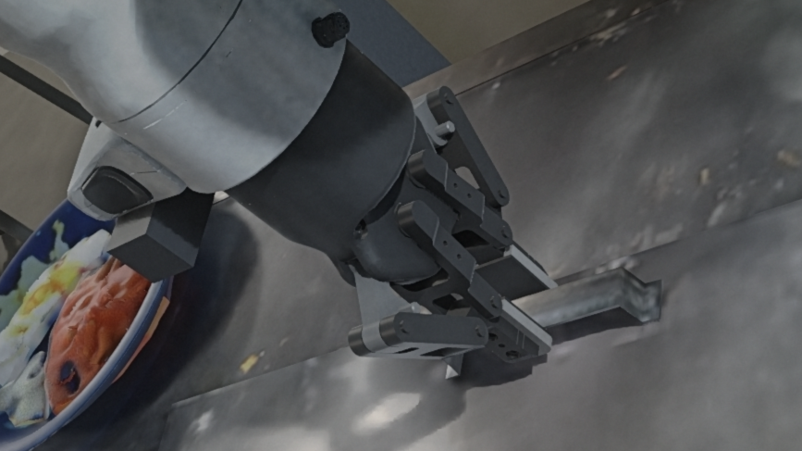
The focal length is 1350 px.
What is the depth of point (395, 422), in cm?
65.1
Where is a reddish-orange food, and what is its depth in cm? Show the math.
Location: (64, 359)
Endpoints: (50, 385), (78, 335)
Span in the image = √((78 − 50)² + (385 − 335)²) = 57 px
Physical span ≈ 3.8 cm
Distance = focal length × physical span ÷ span in the image = 1350 × 3.8 ÷ 57 = 90.0 cm
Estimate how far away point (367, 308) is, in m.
0.522
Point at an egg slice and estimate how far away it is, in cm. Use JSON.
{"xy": [4, 346], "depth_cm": 96.2}
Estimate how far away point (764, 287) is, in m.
0.540
